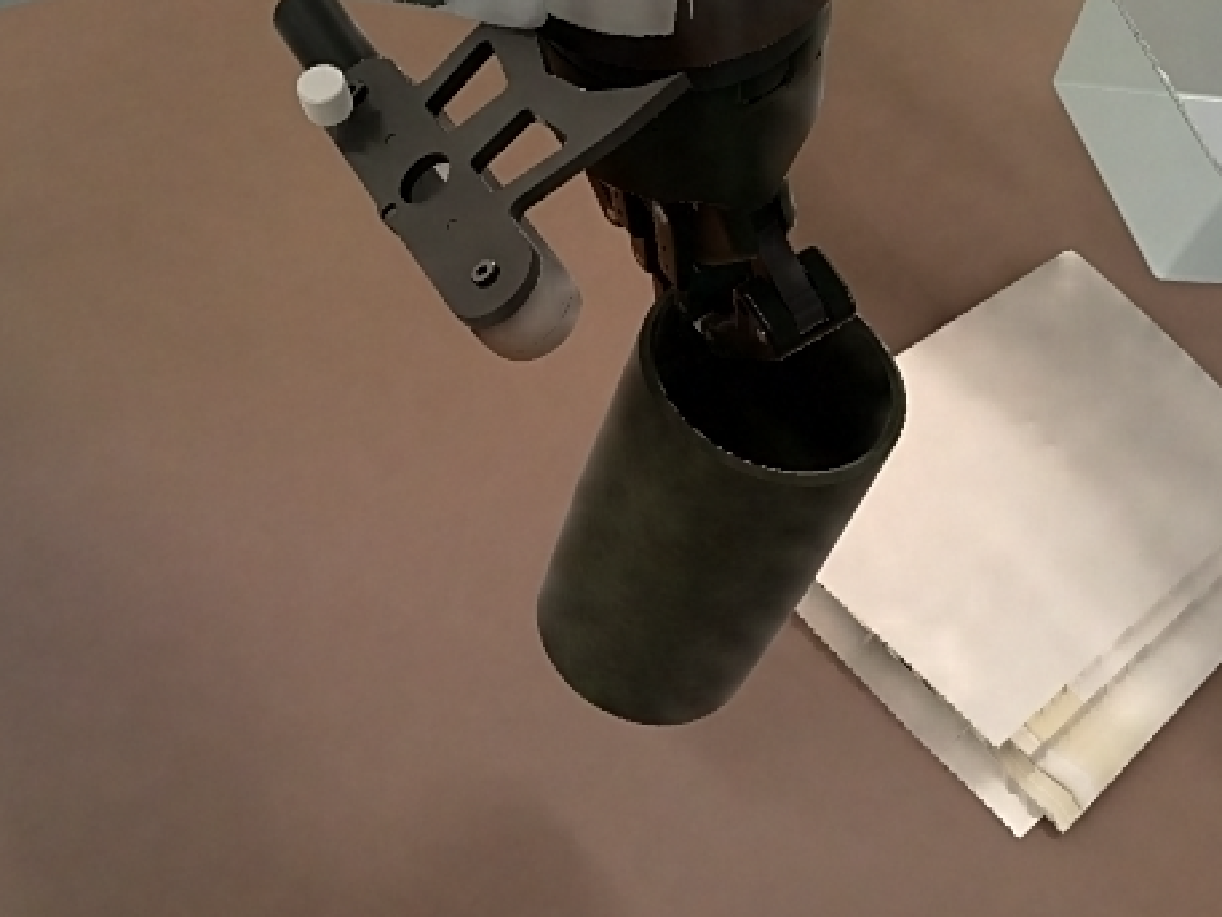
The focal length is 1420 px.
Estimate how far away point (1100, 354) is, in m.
0.903
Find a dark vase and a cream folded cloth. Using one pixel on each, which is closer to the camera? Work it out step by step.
Dark vase: pixel (677, 517), depth ≈ 45.3 cm
Cream folded cloth: pixel (1092, 618), depth ≈ 76.0 cm
Depths: 45.3 < 76.0
Answer: dark vase
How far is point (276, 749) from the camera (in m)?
0.634
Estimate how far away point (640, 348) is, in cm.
44.8
